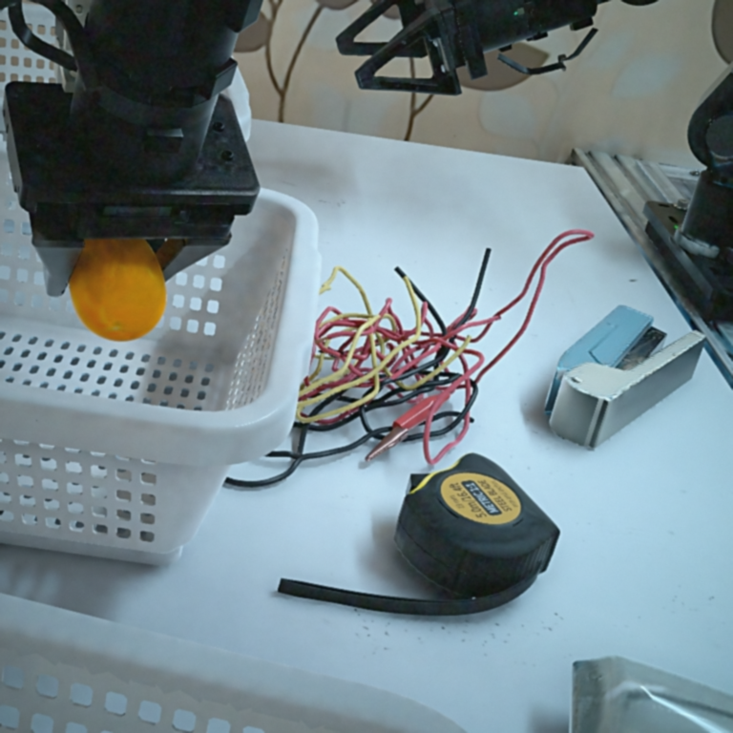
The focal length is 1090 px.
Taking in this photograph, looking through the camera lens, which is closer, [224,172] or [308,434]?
[224,172]

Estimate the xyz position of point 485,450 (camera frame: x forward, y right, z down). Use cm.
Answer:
(63.9, 7.0, 5.0)

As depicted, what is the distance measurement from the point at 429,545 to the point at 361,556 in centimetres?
4.1

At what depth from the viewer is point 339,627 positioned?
1.610 ft

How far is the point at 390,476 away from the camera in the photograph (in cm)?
60.0

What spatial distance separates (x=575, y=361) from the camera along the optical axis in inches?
26.81

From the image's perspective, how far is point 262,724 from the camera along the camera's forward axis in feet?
1.031

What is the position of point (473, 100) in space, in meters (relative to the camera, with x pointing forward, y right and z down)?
(1.175, 0.116, -0.287)

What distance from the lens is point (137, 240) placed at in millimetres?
508

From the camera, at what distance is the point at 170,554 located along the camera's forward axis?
50.4cm

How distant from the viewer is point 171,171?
0.458m

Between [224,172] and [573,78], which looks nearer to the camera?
[224,172]

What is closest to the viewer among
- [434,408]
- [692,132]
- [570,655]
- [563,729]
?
[563,729]

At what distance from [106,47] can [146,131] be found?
1.42 inches

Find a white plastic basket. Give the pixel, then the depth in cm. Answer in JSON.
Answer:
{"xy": [136, 432], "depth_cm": 41.6}

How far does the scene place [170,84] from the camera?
41.5 centimetres

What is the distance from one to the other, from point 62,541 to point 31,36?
0.740ft

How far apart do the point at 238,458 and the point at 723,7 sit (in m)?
0.926

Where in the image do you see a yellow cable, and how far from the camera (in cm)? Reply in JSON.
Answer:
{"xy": [383, 365], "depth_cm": 61.1}
